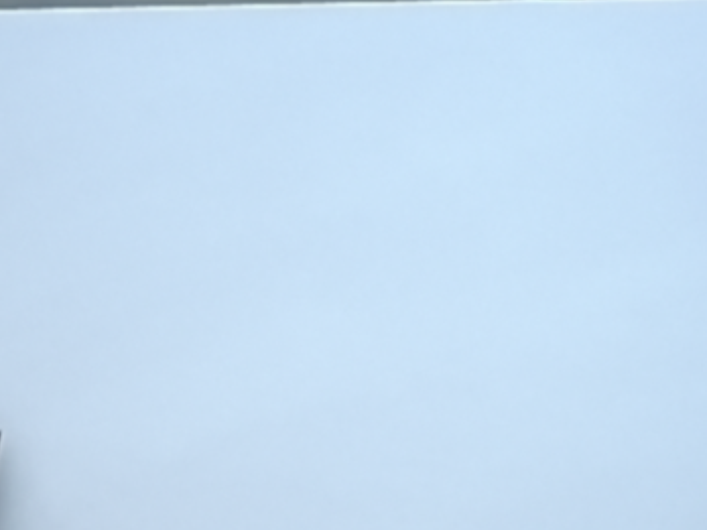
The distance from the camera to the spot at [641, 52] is 13.6 centimeters.
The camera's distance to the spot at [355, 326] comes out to 12.8 centimeters.
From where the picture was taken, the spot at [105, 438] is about 12.5 centimeters away.
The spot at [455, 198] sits 13.1 centimeters from the camera.
